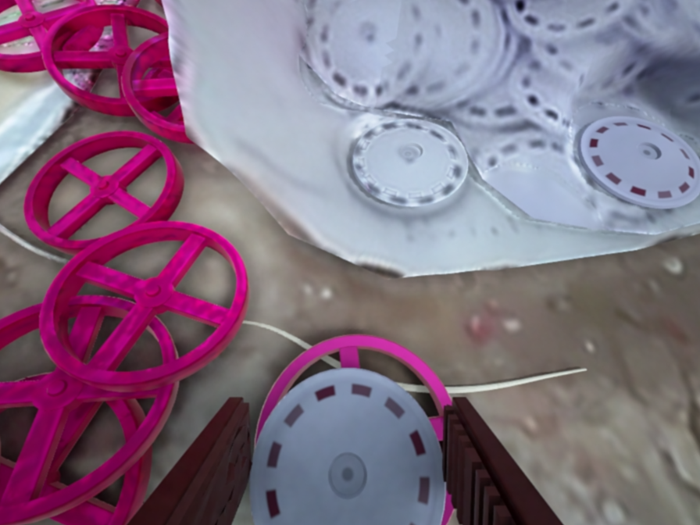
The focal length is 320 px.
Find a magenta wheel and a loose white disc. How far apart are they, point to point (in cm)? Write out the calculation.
Magenta wheel: at (101, 373), depth ≈ 9.5 cm
Loose white disc: at (387, 162), depth ≈ 13.8 cm
Offset in the image plane ≈ 11.7 cm
Depth offset = 13.8 − 9.5 = 4.3 cm
Total distance = √(offset in the image plane² + depth offset²) = √(11.7² + 4.3²) = 12.5 cm
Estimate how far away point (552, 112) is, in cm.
14.2
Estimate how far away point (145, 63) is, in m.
0.159
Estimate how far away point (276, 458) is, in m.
0.086
